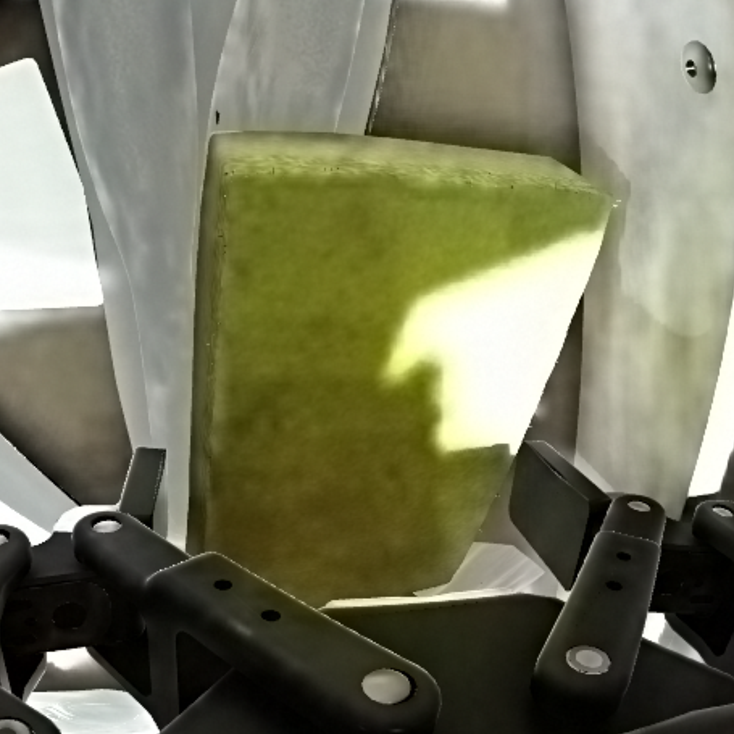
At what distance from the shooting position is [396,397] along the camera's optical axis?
0.395 ft

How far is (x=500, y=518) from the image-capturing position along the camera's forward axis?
0.202 meters

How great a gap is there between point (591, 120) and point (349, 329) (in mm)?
67

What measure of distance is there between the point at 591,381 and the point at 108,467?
0.126 m

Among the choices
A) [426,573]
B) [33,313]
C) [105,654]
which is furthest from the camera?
[426,573]

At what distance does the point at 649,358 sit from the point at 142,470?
0.107m

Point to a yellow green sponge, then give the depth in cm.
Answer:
(337, 479), 12.9 cm

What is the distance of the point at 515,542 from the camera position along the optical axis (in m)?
0.213

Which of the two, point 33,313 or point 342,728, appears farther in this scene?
point 33,313

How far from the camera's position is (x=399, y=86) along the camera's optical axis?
11.5 cm

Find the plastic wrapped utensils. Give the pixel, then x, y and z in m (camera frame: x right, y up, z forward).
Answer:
[205, 4], at (-0.022, 0.054, 0.085)

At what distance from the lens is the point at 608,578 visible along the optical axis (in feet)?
0.292

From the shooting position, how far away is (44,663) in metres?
0.095

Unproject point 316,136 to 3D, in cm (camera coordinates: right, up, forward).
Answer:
(-0.7, 3.8, 10.4)

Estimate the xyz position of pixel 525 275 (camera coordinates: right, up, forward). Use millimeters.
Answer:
(28, 16, 113)

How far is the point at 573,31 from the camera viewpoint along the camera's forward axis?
11.3 cm

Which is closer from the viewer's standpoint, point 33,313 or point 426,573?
point 33,313

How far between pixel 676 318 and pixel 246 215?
80 millimetres

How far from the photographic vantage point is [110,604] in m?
0.097
